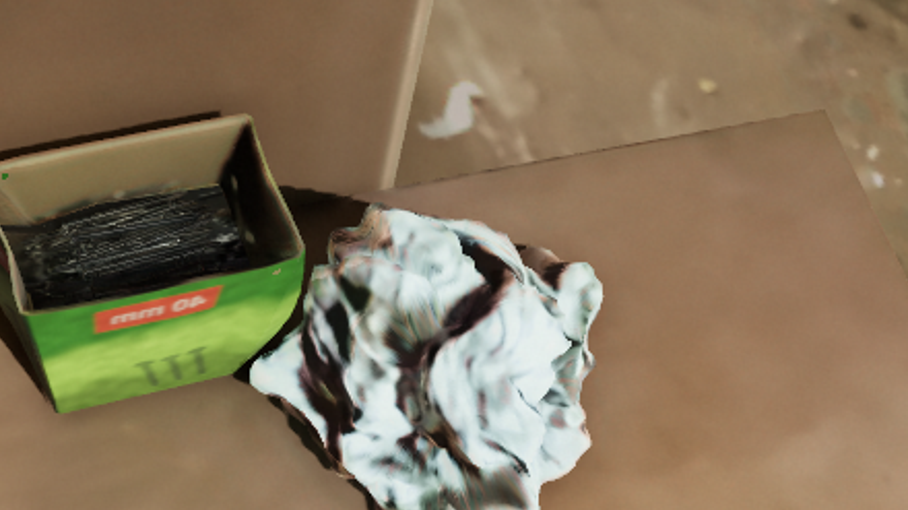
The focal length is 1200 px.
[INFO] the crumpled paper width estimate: 10 cm
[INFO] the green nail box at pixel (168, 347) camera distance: 36 cm
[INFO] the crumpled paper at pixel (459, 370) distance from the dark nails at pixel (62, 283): 12 cm
